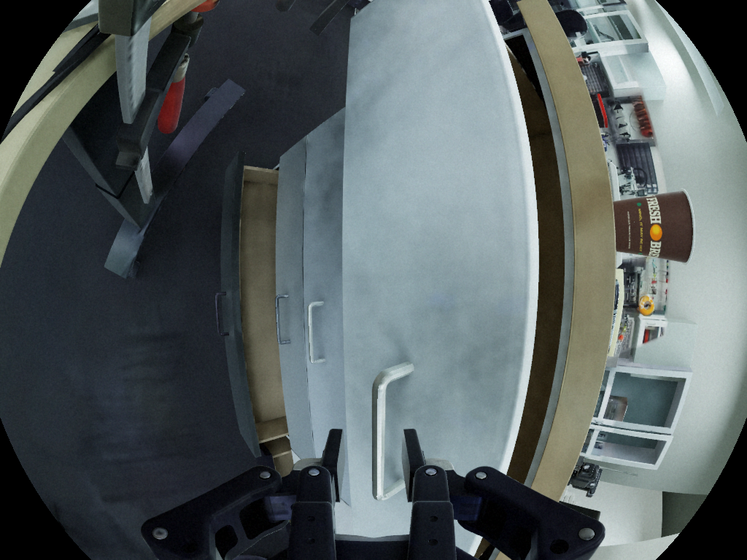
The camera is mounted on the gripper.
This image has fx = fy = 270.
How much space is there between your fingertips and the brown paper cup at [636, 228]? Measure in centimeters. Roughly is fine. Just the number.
33
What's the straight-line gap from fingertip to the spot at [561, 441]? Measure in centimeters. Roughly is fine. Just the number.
18
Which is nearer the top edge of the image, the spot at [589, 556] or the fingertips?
the fingertips
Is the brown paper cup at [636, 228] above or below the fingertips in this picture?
above
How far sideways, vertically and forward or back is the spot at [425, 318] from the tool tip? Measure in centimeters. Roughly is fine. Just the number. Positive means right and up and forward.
[+3, +7, +2]
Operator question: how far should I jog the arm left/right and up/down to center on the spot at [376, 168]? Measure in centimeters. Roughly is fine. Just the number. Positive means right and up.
[+0, +17]
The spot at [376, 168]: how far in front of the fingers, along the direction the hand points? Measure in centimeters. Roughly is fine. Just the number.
4
